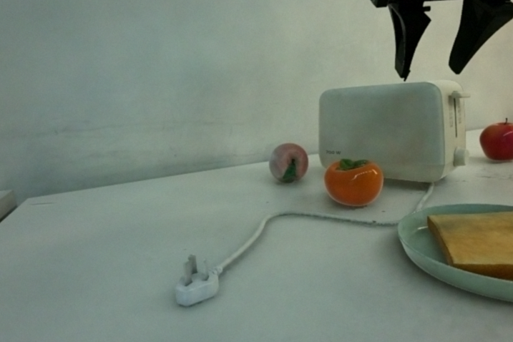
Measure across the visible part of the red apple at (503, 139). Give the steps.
True size ≈ 7.9 cm
Edge pixels: (497, 123), (512, 160)
Size in pixels = √((512 - 497)² + (160 - 123)²) = 40 px
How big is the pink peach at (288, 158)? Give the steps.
True size ≈ 7.6 cm
Edge pixels: (288, 142), (288, 183)
Size in pixels = 183 - 142 = 41 px
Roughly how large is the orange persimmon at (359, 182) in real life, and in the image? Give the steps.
True size ≈ 8.1 cm
Edge pixels: (324, 181), (382, 183)
Size in pixels = √((382 - 324)² + (183 - 181)²) = 58 px
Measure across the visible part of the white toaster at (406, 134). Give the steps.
True size ≈ 24.1 cm
Edge pixels: (318, 134), (465, 134)
Size in pixels = 465 - 318 = 147 px
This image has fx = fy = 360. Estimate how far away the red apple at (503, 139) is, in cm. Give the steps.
Distance = focal length × true size / size in pixels = 360 × 7.9 / 40 = 71.1 cm
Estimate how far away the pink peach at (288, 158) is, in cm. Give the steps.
Distance = focal length × true size / size in pixels = 360 × 7.6 / 41 = 66.7 cm
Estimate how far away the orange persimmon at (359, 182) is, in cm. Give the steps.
Distance = focal length × true size / size in pixels = 360 × 8.1 / 58 = 50.3 cm
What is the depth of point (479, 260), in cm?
29.4
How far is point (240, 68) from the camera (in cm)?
84.7
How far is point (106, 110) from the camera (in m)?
0.76
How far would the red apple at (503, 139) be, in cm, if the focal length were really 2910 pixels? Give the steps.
Distance = focal length × true size / size in pixels = 2910 × 7.9 / 40 = 574.7 cm
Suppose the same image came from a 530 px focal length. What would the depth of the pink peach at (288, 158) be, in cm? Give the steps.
Distance = focal length × true size / size in pixels = 530 × 7.6 / 41 = 98.2 cm
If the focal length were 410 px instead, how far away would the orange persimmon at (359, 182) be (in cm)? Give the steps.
Distance = focal length × true size / size in pixels = 410 × 8.1 / 58 = 57.3 cm
